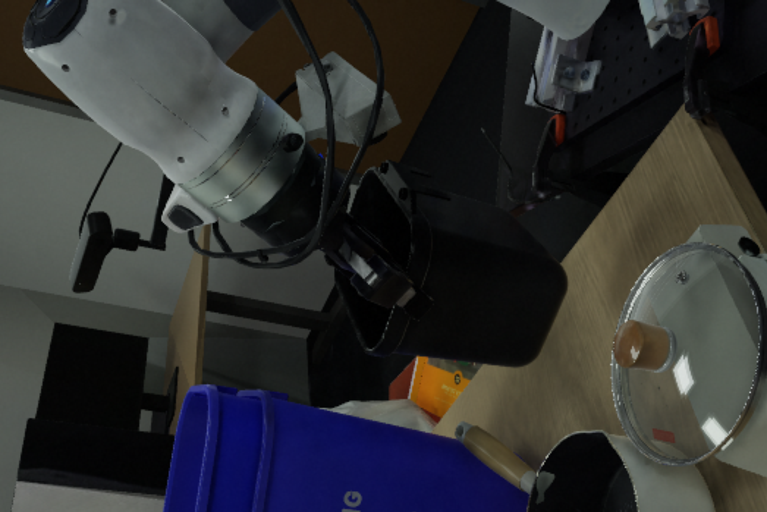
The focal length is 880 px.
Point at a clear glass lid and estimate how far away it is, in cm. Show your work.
Location: (678, 342)
Endpoints: (690, 242), (690, 465)
Apparent size = 465 − 242 = 223 px
True size ≈ 16.7 cm
Depth = focal length × true size / apparent size = 880 × 16.7 / 223 = 65.9 cm
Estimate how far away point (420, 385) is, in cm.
164.6
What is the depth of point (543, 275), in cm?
75.0
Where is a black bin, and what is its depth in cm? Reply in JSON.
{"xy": [468, 251], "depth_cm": 72.3}
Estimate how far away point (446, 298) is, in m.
0.725
